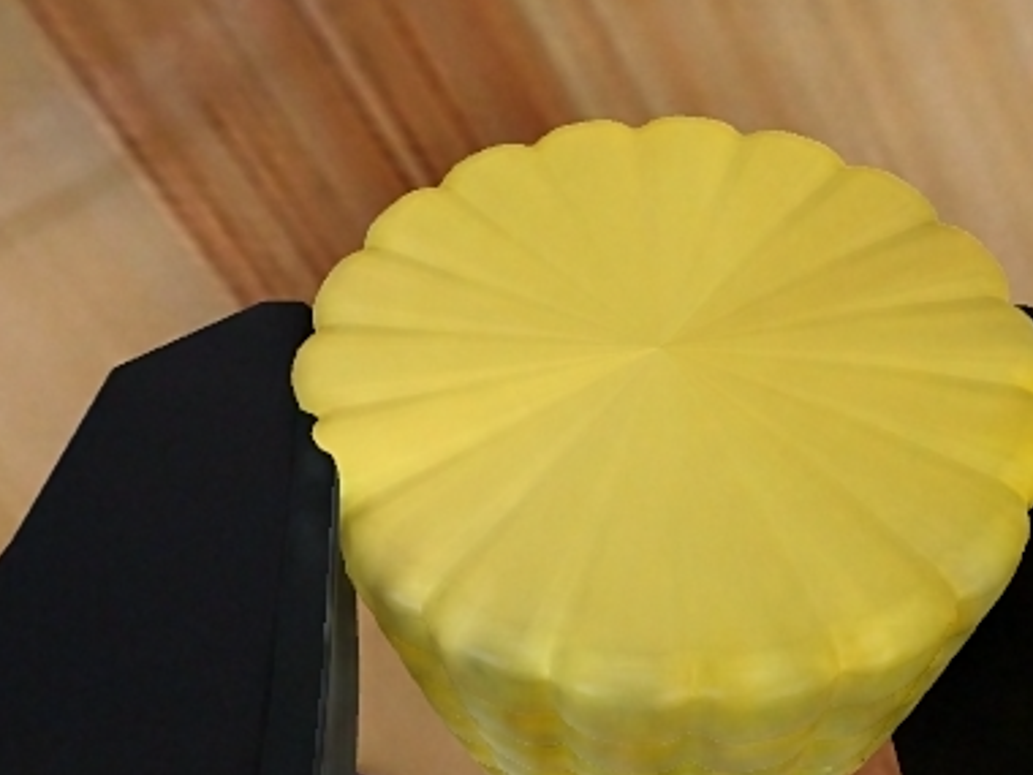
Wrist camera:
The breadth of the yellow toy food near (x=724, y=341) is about 3.2 cm.
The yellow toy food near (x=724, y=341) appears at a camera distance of 6.8 cm.
